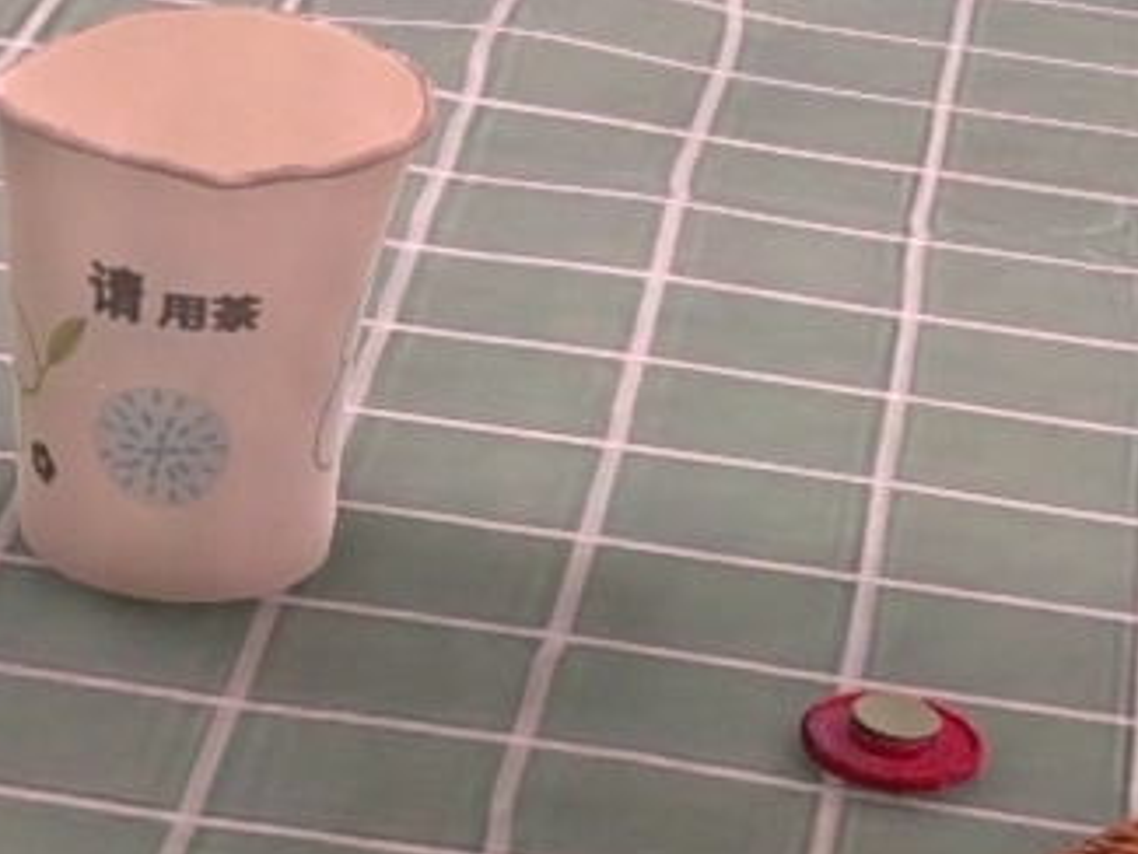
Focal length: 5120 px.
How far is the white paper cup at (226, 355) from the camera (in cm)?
87.1
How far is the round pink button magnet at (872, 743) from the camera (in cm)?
82.0
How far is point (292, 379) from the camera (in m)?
0.820
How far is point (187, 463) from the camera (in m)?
0.822
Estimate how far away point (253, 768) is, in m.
0.787
